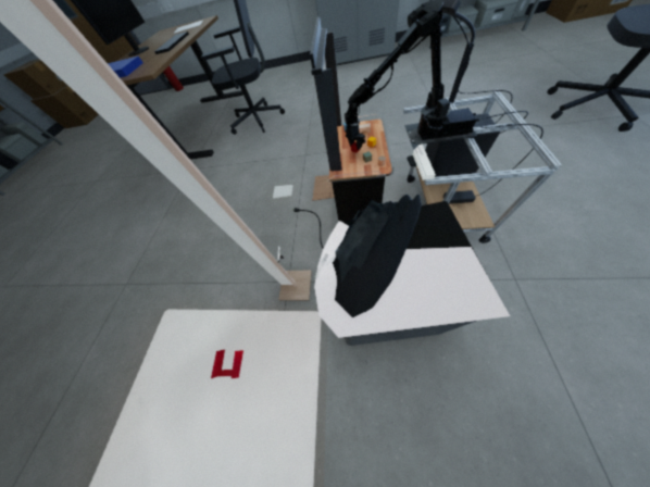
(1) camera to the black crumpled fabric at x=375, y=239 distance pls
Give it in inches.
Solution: Approx. 26.6 inches
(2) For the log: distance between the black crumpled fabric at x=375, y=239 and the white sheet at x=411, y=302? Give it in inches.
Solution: Approx. 8.6 inches
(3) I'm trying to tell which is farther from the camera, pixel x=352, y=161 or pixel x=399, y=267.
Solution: Pixel x=352, y=161
